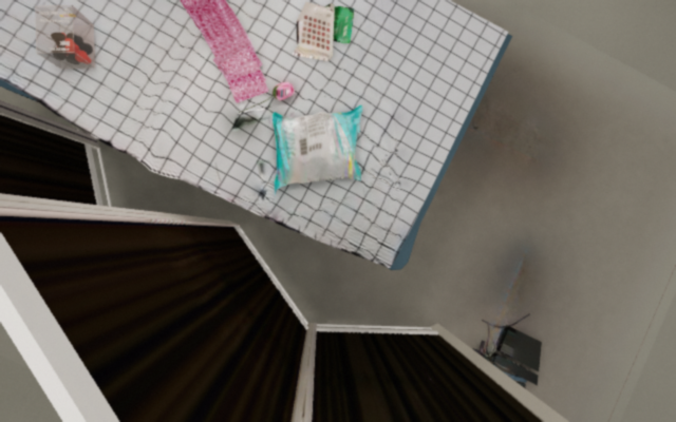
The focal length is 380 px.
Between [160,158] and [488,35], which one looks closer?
[160,158]

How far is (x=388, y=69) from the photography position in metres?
0.982

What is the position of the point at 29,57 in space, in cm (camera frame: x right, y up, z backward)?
(-75.9, 37.8, -92.6)

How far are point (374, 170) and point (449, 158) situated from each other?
0.657ft

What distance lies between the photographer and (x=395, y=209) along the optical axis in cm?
96.5

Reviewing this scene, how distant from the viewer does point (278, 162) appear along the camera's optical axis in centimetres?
92.9

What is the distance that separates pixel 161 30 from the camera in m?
0.950

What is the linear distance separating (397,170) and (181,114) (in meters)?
0.562

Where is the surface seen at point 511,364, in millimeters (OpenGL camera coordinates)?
(752, -665, -1631)

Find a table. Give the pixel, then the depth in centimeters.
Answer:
(405,256), 96.1 centimeters

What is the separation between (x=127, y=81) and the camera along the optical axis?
93.8cm

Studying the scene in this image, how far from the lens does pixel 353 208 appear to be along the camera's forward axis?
958 mm

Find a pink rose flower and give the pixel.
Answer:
(282,88)

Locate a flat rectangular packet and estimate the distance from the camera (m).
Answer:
(314,36), 0.970 m

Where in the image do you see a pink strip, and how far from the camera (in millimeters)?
(222,16), 957 millimeters

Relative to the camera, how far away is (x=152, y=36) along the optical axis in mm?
948

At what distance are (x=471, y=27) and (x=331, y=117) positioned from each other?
1.499 feet

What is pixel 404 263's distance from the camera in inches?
37.81

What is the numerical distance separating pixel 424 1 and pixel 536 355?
4.898ft

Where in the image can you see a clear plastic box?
(62, 23)
